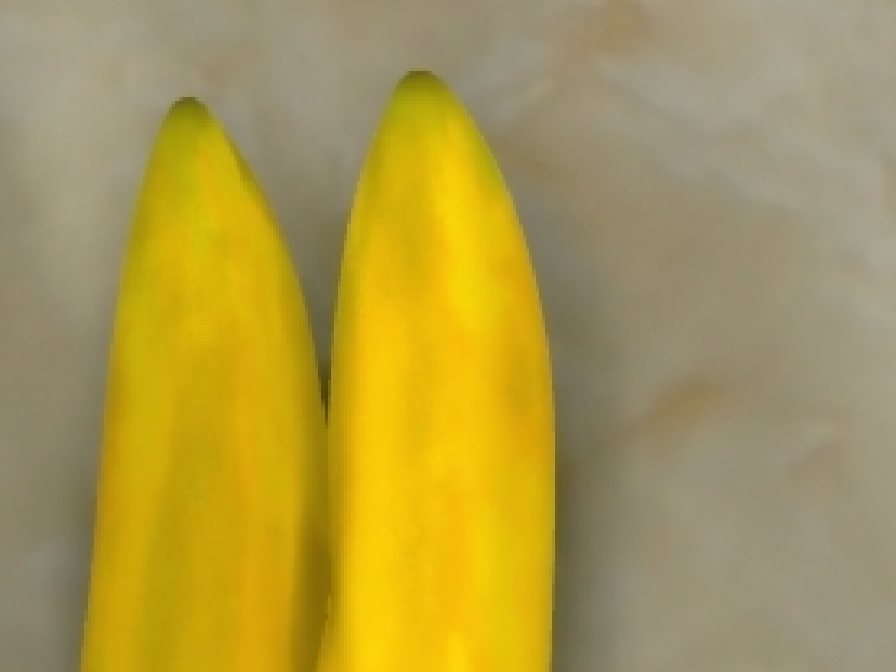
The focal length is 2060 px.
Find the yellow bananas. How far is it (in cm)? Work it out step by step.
Position in the image: (251, 615)
Endpoints: (104, 438), (554, 438)
Span in the image = 554 - 104 = 450 px
Actual span ~ 6.8 cm
Distance = focal length * actual span / span in the image = 2060 * 6.8 / 450 = 31.1 cm
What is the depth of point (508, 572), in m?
0.310
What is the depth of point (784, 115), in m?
0.375
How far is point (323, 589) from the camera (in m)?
0.314
